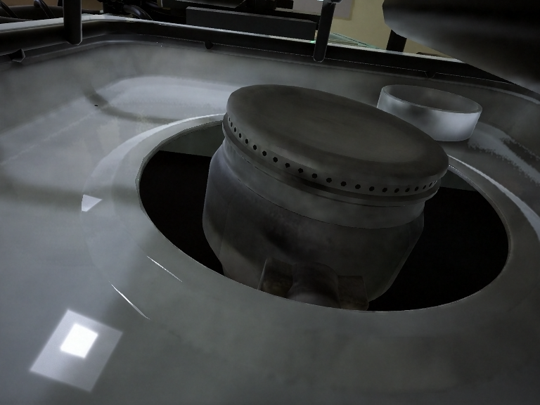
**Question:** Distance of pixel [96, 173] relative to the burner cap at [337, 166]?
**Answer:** Approximately 65 millimeters.

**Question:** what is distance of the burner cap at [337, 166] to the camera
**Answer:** Approximately 68 millimeters.

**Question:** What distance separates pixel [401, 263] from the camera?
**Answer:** Approximately 90 millimeters.

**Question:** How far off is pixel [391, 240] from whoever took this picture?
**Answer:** Approximately 81 millimeters.

